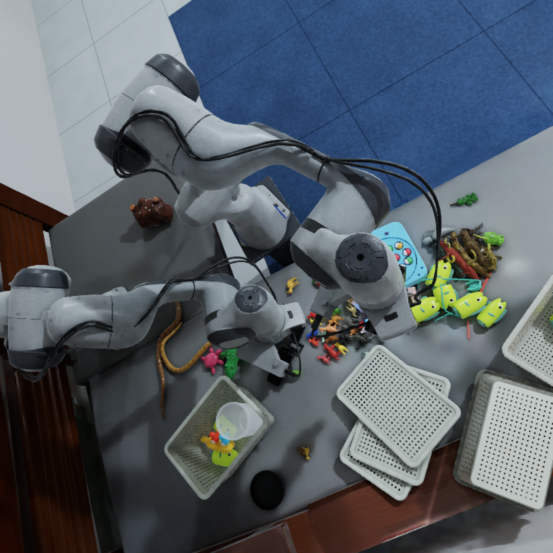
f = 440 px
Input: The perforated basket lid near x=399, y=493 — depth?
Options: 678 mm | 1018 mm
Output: 1018 mm
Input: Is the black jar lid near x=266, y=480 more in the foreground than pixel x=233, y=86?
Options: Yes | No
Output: Yes
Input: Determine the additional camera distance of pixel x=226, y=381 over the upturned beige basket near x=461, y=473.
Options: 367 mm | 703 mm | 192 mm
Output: 192 mm
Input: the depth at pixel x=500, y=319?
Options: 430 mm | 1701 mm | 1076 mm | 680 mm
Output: 1076 mm
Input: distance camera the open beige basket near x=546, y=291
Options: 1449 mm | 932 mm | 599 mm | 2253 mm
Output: 932 mm
